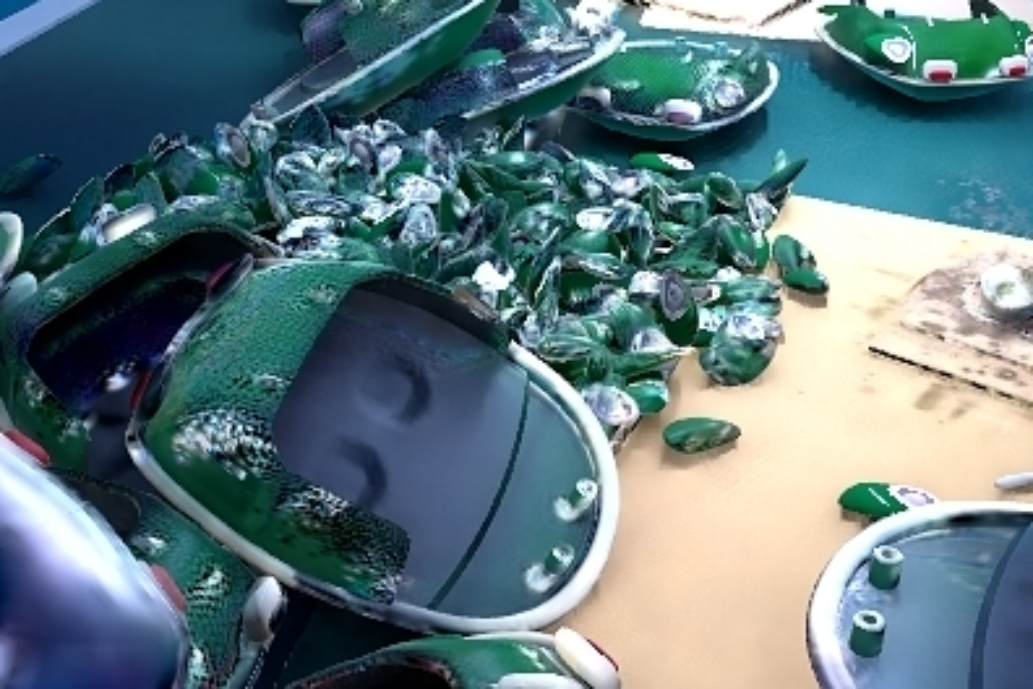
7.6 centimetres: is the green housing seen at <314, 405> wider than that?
yes
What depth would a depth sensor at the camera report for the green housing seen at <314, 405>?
Looks like 51.1 centimetres.
